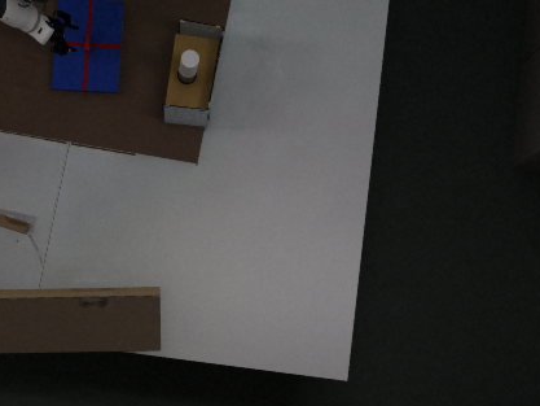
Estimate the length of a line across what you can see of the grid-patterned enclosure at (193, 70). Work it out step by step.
Actual span ≈ 34.9 cm
Edges: (183, 124), (202, 23)
Span in pixels = √((202 − 183)² + (124 − 23)²) = 103 px
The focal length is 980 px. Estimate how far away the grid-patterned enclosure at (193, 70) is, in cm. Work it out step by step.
Distance = focal length × actual span / span in pixels = 980 × 34.9 / 103 = 332.1 cm
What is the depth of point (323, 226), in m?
3.401
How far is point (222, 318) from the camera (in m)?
3.377
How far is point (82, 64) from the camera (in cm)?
343.7
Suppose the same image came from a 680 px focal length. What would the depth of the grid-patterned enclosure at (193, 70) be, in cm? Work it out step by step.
Distance = focal length × actual span / span in pixels = 680 × 34.9 / 103 = 230.4 cm
